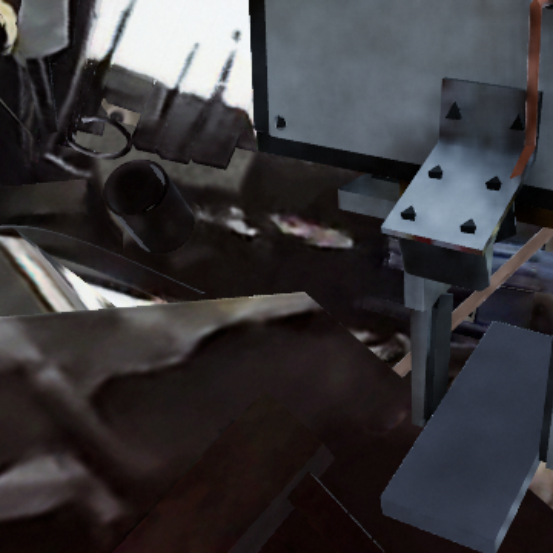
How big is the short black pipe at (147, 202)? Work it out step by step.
True span ~ 13.6 cm
Edge pixels: (118, 167), (182, 244)
Apparent span = sqrt((182 - 118)**2 + (244 - 167)**2) = 100 px
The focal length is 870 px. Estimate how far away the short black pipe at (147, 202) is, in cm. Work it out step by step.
Depth = focal length * true span / apparent span = 870 * 13.6 / 100 = 118.3 cm
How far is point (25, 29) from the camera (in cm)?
114.5
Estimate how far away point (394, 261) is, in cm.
117.1
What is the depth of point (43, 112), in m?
1.089
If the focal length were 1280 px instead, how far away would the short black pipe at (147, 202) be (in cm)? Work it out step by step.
Depth = focal length * true span / apparent span = 1280 * 13.6 / 100 = 174.1 cm
